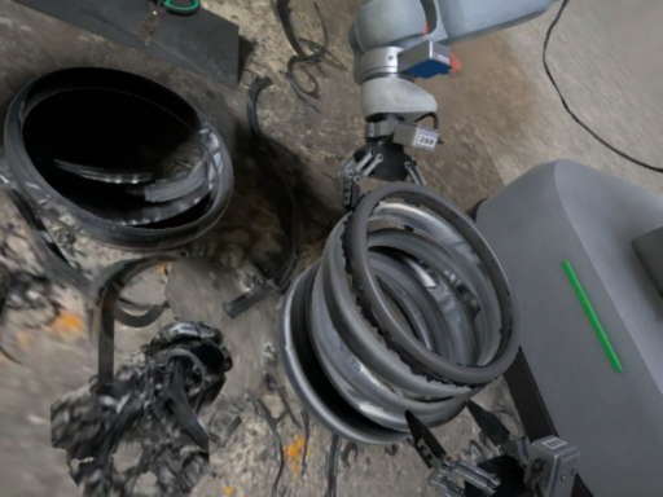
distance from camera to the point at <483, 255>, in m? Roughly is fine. 0.62 metres
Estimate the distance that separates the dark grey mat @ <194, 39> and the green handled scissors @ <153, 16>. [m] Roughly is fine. 0.07 metres
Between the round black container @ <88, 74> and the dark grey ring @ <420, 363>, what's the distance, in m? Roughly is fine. 0.53 metres
